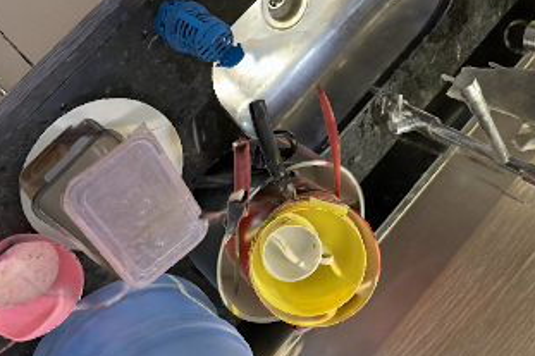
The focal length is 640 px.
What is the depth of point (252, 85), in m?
1.140
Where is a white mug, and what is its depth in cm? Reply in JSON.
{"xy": [295, 255], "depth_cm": 92.7}
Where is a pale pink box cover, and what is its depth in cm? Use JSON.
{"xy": [152, 224], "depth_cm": 78.7}
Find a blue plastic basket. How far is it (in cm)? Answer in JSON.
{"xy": [198, 35], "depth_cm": 73.1}
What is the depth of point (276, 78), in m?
1.166
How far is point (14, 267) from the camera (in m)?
0.793
